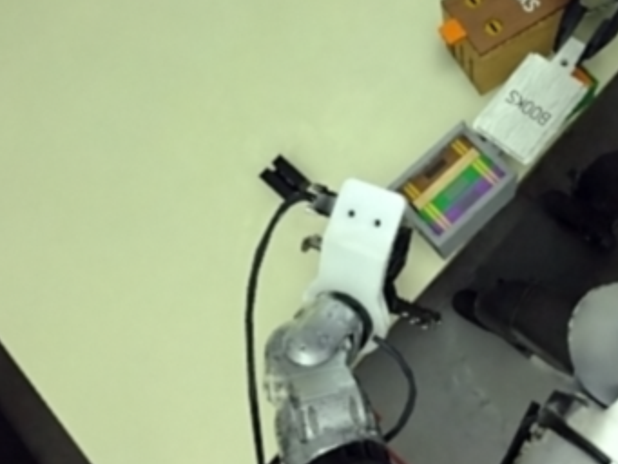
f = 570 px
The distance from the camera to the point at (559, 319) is 659 mm.
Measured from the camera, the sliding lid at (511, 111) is 506 mm away.
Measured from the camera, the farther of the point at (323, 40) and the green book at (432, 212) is the point at (323, 40).
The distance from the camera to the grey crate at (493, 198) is 505 mm.
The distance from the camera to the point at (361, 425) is 353 mm.
